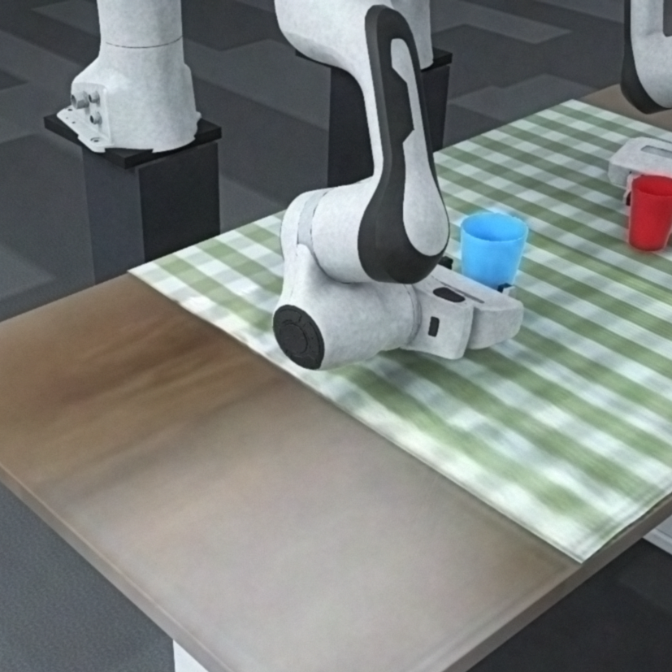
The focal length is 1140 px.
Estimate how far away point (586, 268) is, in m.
1.44
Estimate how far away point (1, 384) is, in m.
1.23
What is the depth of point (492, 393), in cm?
121.1
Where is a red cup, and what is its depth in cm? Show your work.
Position in the image: (665, 192)
Endpoints: (653, 251), (658, 175)
Size in the image = √((658 - 653)² + (251 - 175)²) = 76 px
Actual size ≈ 9.8 cm
Depth = focal length × actual size / size in the image = 1140 × 9.8 / 76 = 147.0 cm
